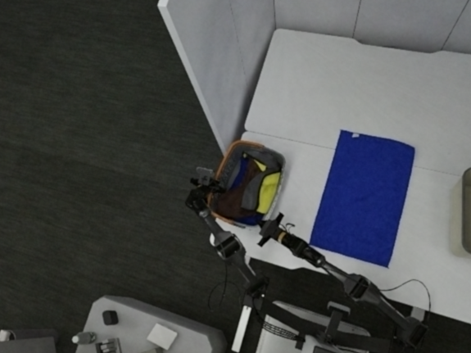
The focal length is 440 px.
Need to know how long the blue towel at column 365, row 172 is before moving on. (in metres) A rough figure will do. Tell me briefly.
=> 0.6 m, roughly.
